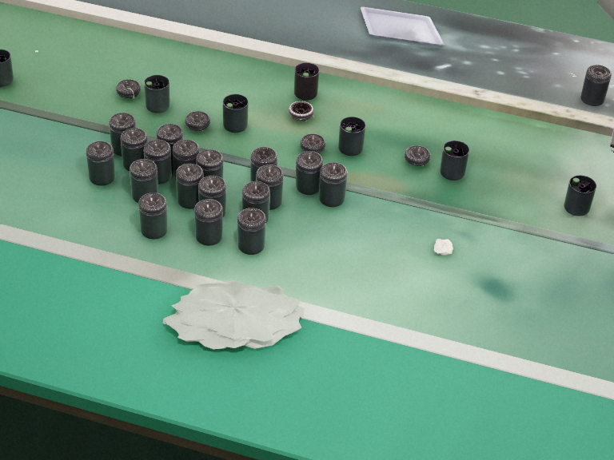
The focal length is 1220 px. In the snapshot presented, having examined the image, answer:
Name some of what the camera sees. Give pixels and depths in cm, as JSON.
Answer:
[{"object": "black housing", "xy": [233, 110], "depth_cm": 290.8}, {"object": "white rail", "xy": [472, 93], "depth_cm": 307.5}, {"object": "white tray", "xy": [402, 23], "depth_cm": 329.4}]

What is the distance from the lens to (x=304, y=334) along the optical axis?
2.459m

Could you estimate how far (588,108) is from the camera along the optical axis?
3055 millimetres

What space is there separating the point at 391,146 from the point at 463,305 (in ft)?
1.764

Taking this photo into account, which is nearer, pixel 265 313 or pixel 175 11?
pixel 265 313

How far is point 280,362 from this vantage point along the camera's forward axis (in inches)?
94.53

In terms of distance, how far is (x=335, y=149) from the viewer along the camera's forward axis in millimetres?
2929

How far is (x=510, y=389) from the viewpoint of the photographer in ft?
7.798

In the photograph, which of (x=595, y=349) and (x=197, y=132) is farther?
(x=197, y=132)

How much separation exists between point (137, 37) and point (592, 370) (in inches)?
59.64

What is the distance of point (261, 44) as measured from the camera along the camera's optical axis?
10.486 ft

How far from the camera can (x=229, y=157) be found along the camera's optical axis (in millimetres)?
2884

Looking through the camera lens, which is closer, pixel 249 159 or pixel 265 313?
pixel 265 313

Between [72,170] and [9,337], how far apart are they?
544 millimetres

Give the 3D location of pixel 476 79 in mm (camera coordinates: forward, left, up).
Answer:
(3124, -435, 386)

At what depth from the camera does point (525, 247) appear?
270.6cm

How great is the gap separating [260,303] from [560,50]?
124.7 cm

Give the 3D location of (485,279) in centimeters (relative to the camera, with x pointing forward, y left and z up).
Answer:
(262.7, -38.5, -10.8)
